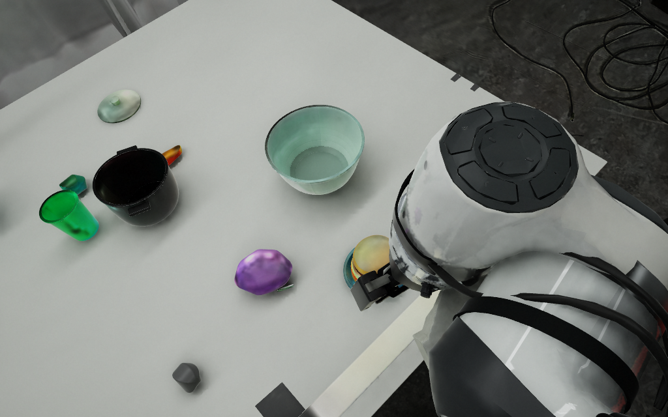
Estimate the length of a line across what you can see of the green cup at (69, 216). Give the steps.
Physical span ≈ 6.0 cm
Edge pixels: (62, 231), (79, 199)
Span in the image = √((79 - 62)² + (231 - 199)²) = 36 px
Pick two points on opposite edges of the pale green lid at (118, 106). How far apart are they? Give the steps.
Physical span ≈ 9.1 cm
Edge pixels: (98, 116), (139, 96)
Span in the image = √((139 - 98)² + (116 - 96)²) = 46 px
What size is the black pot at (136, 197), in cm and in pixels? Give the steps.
Physical span ≈ 13.3 cm
Edge pixels: (110, 157), (168, 215)
Span in the image = √((168 - 110)² + (215 - 157)²) = 82 px
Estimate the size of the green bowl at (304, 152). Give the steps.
Physical span ≈ 15.8 cm
Edge pixels: (285, 114), (349, 178)
Span in the image = √((349 - 285)² + (178 - 114)²) = 91 px
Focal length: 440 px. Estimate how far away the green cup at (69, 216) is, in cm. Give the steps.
Depth = focal length × physical span / span in the image = 440 × 6.0 / 36 = 73.3 cm
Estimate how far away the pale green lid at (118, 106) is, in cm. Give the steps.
Depth = focal length × physical span / span in the image = 440 × 9.1 / 46 = 87.0 cm
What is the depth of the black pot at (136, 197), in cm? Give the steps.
Depth = focal length × physical span / span in the image = 440 × 13.3 / 82 = 71.4 cm
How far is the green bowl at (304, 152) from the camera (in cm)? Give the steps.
Depth = focal length × physical span / span in the image = 440 × 15.8 / 91 = 76.4 cm
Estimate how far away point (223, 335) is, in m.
0.649
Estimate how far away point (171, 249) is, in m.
0.733
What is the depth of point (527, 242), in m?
0.248
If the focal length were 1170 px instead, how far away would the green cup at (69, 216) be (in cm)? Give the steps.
Depth = focal length × physical span / span in the image = 1170 × 6.0 / 36 = 195.0 cm
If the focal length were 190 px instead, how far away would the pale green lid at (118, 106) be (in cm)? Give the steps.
Depth = focal length × physical span / span in the image = 190 × 9.1 / 46 = 37.6 cm
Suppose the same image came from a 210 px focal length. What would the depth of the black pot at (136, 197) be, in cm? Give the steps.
Depth = focal length × physical span / span in the image = 210 × 13.3 / 82 = 34.1 cm
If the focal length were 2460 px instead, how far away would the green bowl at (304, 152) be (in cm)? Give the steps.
Depth = focal length × physical span / span in the image = 2460 × 15.8 / 91 = 427.1 cm
